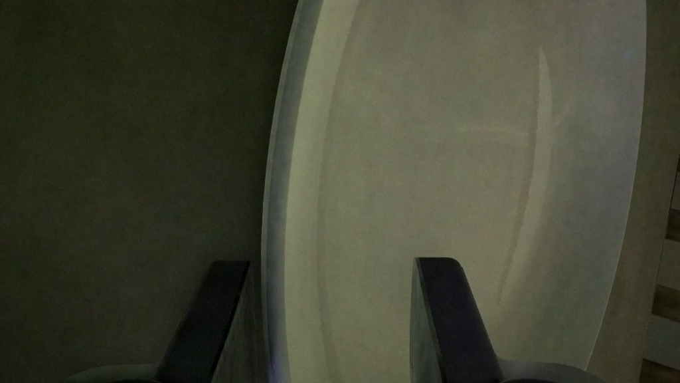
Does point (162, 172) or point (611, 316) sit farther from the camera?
Point (611, 316).
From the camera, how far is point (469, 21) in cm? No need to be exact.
16 centimeters.
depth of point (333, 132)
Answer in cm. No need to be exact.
12 centimeters.
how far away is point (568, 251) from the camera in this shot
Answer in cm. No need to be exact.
24 centimeters.
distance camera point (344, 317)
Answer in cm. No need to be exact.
14 centimeters.
